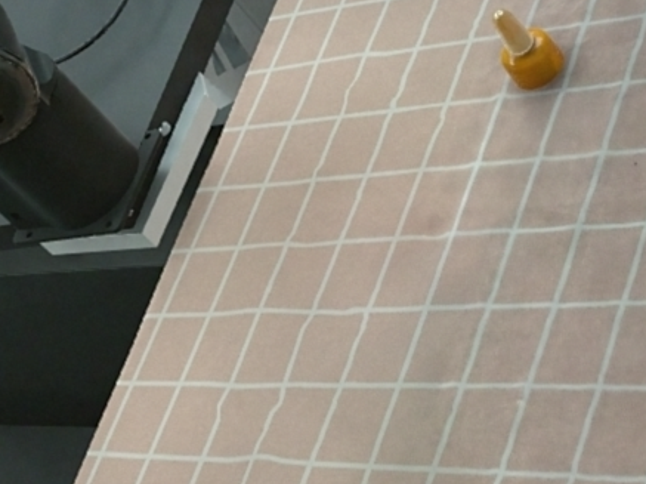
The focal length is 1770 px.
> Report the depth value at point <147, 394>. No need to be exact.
103 cm.
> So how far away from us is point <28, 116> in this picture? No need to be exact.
103 cm.
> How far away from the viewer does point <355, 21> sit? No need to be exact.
113 cm.
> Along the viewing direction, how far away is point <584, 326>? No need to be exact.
88 cm.
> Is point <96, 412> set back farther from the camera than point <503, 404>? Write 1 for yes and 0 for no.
1
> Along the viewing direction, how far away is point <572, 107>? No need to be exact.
97 cm.
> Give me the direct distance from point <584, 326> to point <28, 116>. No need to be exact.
35 cm.
